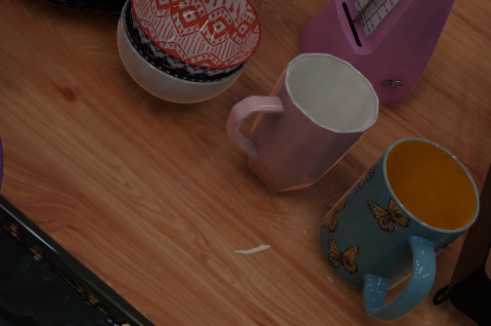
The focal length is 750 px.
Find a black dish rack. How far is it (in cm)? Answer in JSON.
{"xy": [479, 307], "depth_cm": 61.4}
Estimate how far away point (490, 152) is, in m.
0.800
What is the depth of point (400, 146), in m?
0.602
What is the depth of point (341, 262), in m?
0.622
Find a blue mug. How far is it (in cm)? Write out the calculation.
Location: (433, 186)
Edge pixels: (349, 283), (461, 162)
Size in the image = √((461 - 349)² + (283 - 162)²) = 165 px
Physical size ≈ 13.4 cm
Distance from the camera = focal length × physical size / size in the image = 750 × 13.4 / 165 = 60.9 cm
